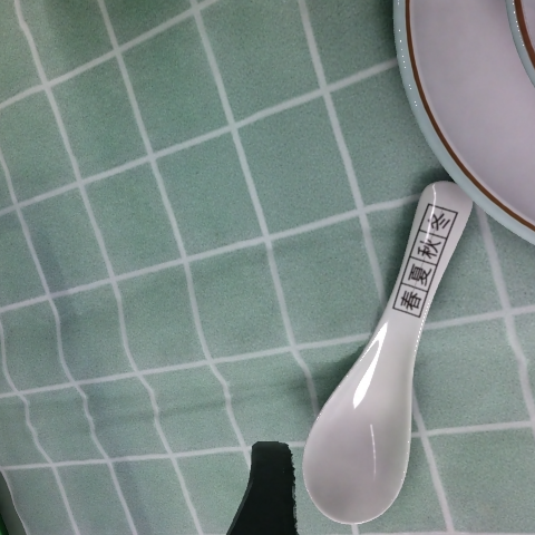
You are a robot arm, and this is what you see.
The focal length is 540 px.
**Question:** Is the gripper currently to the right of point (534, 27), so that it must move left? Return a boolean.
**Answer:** false

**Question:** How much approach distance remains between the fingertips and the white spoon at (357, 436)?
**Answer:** 4.0 inches

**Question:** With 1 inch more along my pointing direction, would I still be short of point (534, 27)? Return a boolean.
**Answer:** true

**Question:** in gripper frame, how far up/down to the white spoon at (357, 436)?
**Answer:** 2.1 inches down

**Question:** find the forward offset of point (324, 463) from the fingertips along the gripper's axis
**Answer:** 3.7 inches

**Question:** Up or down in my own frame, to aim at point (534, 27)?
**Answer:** up

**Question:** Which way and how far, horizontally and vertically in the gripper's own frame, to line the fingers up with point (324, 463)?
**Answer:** 0.1 inches left and 2.4 inches down

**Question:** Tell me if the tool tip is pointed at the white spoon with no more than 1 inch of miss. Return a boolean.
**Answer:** false

